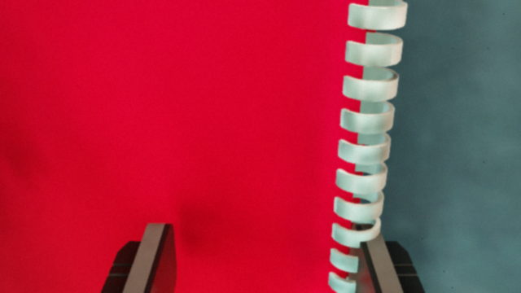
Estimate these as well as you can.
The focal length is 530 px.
Input: Is the spot at (80, 247) located at the right of the gripper, in this picture? True or false?
Output: false
Input: How would you describe where the spot at (235, 54) is, relative to the fingers, on all three gripper axes? Measure in centimetres. Roughly is fine. Spell it out.
Output: one centimetre to the left, six centimetres up, one centimetre forward
Input: Under 20 centimetres from my fingertips to the spot at (97, 285)? True or false?
Output: true
Input: if the hand moves 1 centimetre straight ahead, does it still fall short of the spot at (80, 247)
True or false?
Output: true
